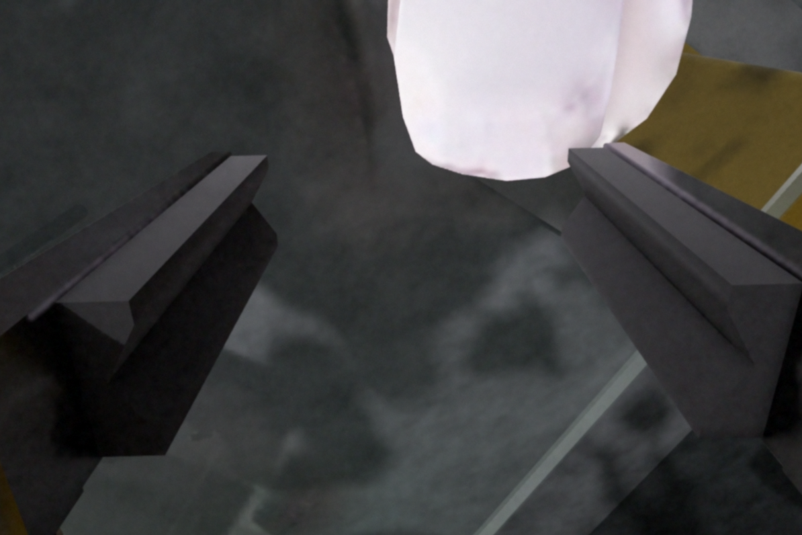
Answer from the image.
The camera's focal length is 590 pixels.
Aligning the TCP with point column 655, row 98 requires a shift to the right.
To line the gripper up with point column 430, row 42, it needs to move 3 millimeters right.
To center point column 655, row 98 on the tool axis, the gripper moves 59 millimeters right and 17 millimeters up.
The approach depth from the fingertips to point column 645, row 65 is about 21 millimeters.
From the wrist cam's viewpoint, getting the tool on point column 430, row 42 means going up.
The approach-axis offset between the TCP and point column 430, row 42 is 17 millimeters.
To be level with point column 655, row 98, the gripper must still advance 21 millimeters.
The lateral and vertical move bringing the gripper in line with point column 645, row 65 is 55 millimeters right and 25 millimeters up.
